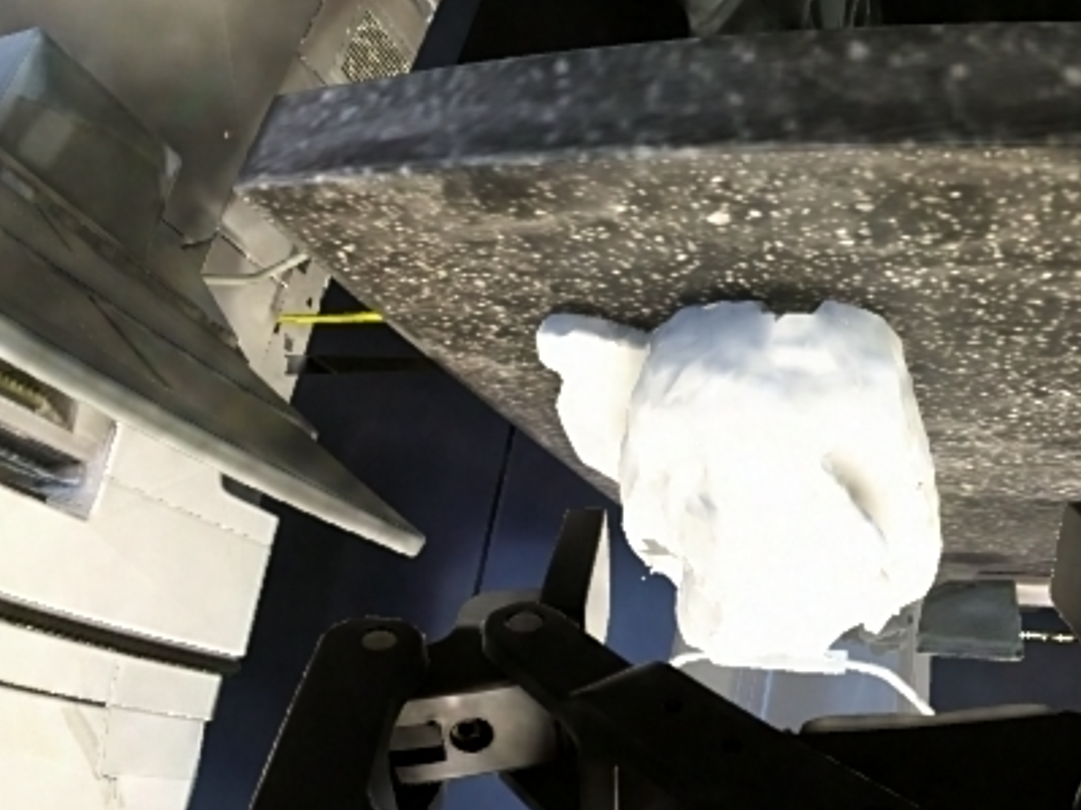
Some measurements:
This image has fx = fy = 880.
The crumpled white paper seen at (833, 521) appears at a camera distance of 205 millimetres.
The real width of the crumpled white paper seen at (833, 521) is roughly 90 millimetres.
